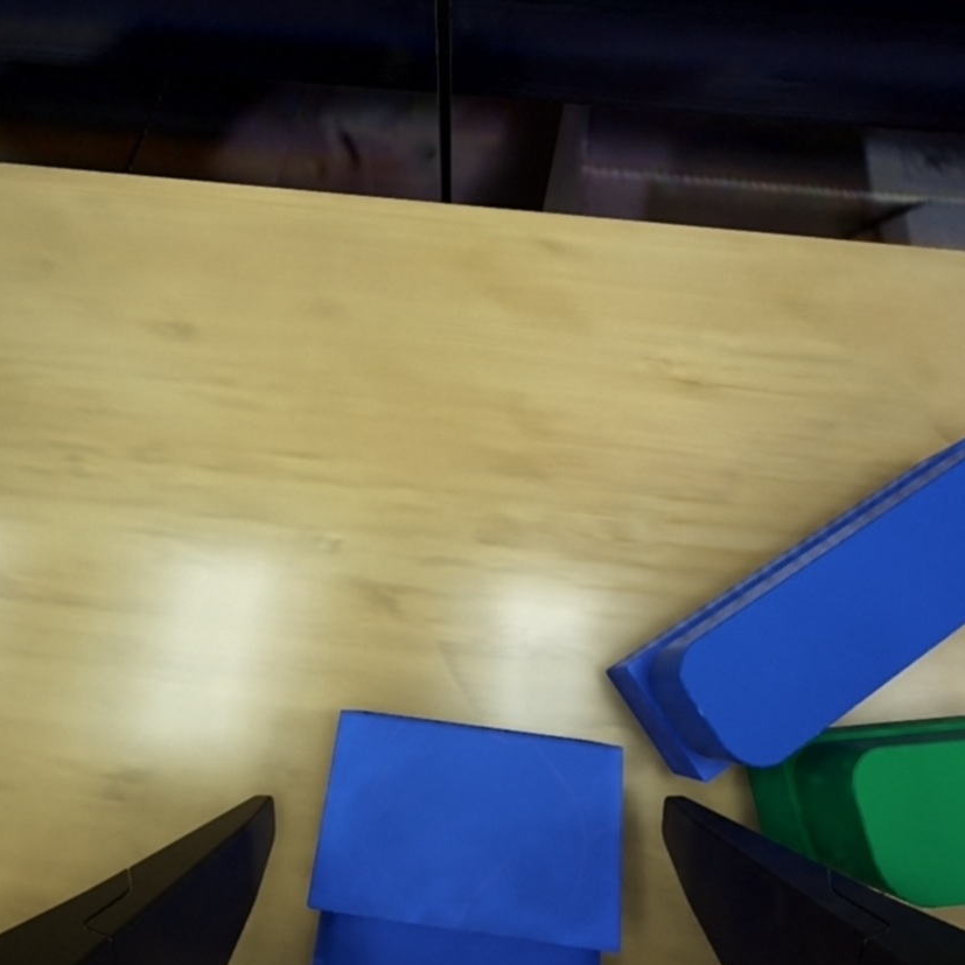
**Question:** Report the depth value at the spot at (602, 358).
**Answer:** About 195 millimeters.

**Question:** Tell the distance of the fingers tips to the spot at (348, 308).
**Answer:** About 163 millimeters.

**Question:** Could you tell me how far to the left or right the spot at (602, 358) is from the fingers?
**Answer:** 50 millimeters right.

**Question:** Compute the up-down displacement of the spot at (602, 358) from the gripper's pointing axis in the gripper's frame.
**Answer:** 103 millimeters up.

